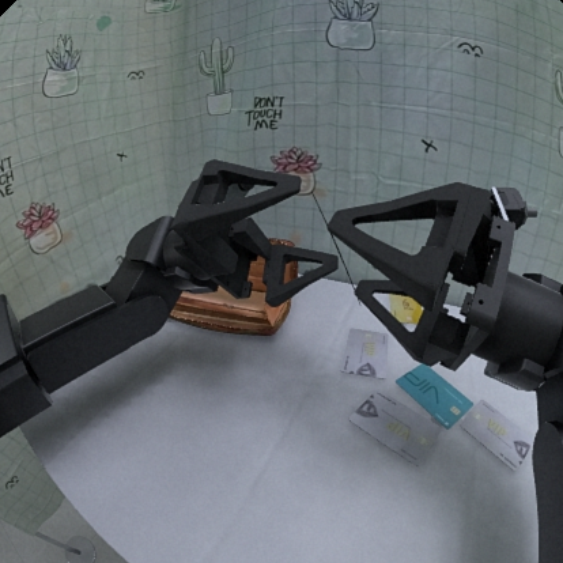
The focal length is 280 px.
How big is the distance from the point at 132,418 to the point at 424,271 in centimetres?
30.5

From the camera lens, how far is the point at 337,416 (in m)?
0.25

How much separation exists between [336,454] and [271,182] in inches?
9.14

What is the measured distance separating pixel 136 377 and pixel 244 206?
0.26 metres

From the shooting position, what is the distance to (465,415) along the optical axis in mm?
231

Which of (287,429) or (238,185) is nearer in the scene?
(287,429)

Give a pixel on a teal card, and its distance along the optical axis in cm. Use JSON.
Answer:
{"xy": [449, 399], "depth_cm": 25.2}

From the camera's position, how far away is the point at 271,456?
0.22 m

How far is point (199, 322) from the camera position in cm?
39.1

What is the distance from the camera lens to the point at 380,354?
12.88 inches

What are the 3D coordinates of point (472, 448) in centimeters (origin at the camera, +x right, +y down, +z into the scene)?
(18.9, 16.0, 19.5)

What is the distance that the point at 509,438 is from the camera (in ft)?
0.62

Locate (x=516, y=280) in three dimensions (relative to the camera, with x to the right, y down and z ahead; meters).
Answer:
(0.129, -0.003, 0.117)

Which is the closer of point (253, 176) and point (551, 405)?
point (551, 405)

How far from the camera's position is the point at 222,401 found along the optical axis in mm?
276

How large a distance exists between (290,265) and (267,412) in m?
0.23

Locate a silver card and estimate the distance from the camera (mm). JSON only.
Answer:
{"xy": [367, 359], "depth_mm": 320}

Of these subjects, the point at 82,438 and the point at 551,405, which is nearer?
the point at 551,405

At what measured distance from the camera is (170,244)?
0.25 meters
